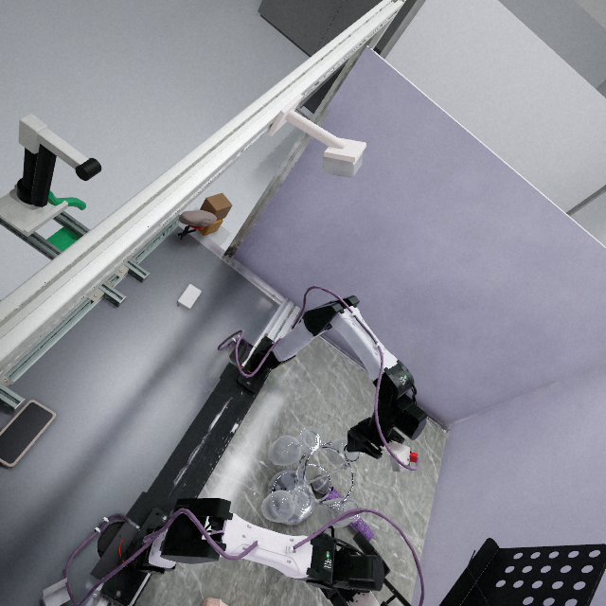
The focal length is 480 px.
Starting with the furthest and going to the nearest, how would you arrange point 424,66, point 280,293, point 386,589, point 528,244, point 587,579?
1. point 424,66
2. point 280,293
3. point 386,589
4. point 528,244
5. point 587,579

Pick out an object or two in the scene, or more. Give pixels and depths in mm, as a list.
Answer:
- clear wine glass [300,502]: 1122 mm
- black music stand [479,575]: 1025 mm
- silver stand [291,483]: 1363 mm
- phone [22,441]: 1105 mm

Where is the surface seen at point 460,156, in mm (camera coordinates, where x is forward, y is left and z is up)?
(1111, -367, 341)

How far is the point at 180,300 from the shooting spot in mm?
1483

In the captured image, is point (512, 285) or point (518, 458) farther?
point (518, 458)

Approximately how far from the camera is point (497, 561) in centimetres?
104.0

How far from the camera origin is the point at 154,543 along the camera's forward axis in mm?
966

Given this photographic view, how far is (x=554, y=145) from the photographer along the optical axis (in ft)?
6.712

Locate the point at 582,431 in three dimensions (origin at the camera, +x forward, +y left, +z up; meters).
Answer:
(1.263, -0.741, -0.340)

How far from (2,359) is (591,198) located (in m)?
2.422

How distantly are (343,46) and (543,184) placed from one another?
1756mm

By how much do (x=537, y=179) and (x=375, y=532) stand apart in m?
1.677

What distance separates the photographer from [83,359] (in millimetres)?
1272

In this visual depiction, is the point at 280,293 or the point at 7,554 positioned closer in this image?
the point at 7,554

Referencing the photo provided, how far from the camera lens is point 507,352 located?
4.814 feet

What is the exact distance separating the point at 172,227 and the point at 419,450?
1.158 metres

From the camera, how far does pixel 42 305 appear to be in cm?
32.0

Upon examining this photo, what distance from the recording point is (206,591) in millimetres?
1149
